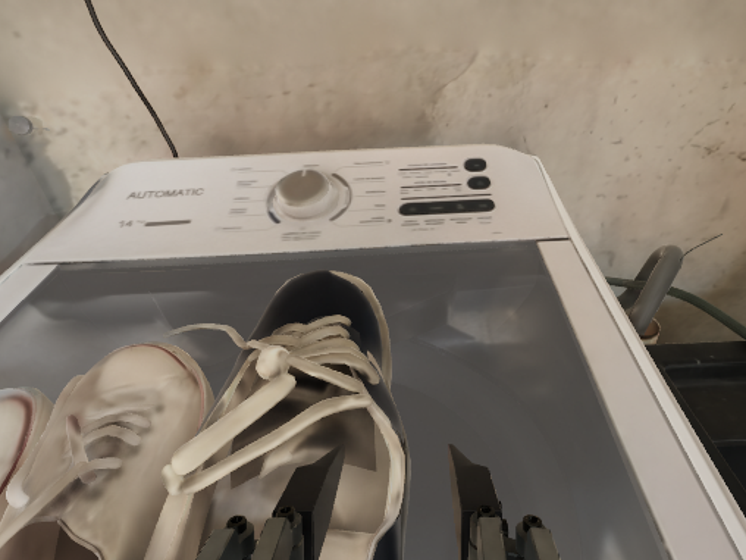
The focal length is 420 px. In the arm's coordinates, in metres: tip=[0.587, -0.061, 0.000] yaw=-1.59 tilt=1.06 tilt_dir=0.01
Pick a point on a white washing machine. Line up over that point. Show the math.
White washing machine: at (226, 185)
Where the gripper would land: (402, 498)
Error right in the image ≈ -0.211 m
Error up in the image ≈ 0.344 m
Image right, in the arm's axes = (cos(yaw), sin(yaw)) = (cos(-1.59), sin(-1.59)) = (-0.019, -1.000)
Image up, in the arm's axes = (-sin(yaw), cos(yaw)) = (1.000, -0.019)
Move = error right * image right + error up * image up = -0.211 * (-0.019, -1.000) + 0.344 * (1.000, -0.019) = (0.348, 0.204) m
New position = tip + move = (0.587, -0.061) + (0.348, 0.204) = (0.935, 0.143) m
Distance to move = sqrt(0.348^2 + 0.204^2) = 0.403 m
Already lined up (within 0.02 m)? 0.403 >= 0.02, so no
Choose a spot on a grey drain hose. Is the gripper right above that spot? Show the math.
Grey drain hose: at (642, 304)
Where the gripper would land: (402, 498)
Error right in the image ≈ 0.284 m
Error up in the image ≈ 0.307 m
Image right, in the arm's axes = (cos(yaw), sin(yaw)) = (cos(-1.59), sin(-1.59)) = (-0.019, -1.000)
Image up, in the arm's axes = (-sin(yaw), cos(yaw)) = (1.000, -0.019)
Move = error right * image right + error up * image up = 0.284 * (-0.019, -1.000) + 0.307 * (1.000, -0.019) = (0.302, -0.290) m
New position = tip + move = (0.587, -0.061) + (0.302, -0.290) = (0.889, -0.351) m
Distance to move = sqrt(0.302^2 + (-0.290)^2) = 0.419 m
Lined up (within 0.02 m)? 0.419 >= 0.02, so no
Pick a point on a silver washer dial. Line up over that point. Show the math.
Silver washer dial: at (314, 196)
Where the gripper would land: (402, 498)
Error right in the image ≈ -0.099 m
Error up in the image ≈ 0.298 m
Image right, in the arm's axes = (cos(yaw), sin(yaw)) = (cos(-1.59), sin(-1.59)) = (-0.019, -1.000)
Image up, in the arm's axes = (-sin(yaw), cos(yaw)) = (1.000, -0.019)
Move = error right * image right + error up * image up = -0.099 * (-0.019, -1.000) + 0.298 * (1.000, -0.019) = (0.300, 0.093) m
New position = tip + move = (0.587, -0.061) + (0.300, 0.093) = (0.887, 0.032) m
Distance to move = sqrt(0.300^2 + 0.093^2) = 0.314 m
Already lined up (within 0.02 m)? 0.314 >= 0.02, so no
